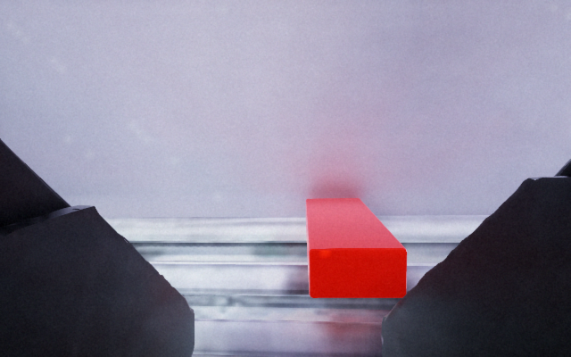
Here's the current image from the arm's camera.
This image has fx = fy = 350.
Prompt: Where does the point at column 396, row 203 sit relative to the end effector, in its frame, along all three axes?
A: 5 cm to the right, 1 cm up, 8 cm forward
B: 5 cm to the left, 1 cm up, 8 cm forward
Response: A: 5 cm to the right, 1 cm up, 8 cm forward

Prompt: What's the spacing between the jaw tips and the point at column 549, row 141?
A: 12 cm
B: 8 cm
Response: A: 12 cm

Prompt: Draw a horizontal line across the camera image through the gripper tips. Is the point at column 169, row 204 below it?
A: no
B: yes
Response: A: no

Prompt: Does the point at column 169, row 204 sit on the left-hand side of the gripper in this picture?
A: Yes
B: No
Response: A: Yes

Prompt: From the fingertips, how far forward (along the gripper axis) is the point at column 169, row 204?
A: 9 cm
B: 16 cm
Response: A: 9 cm

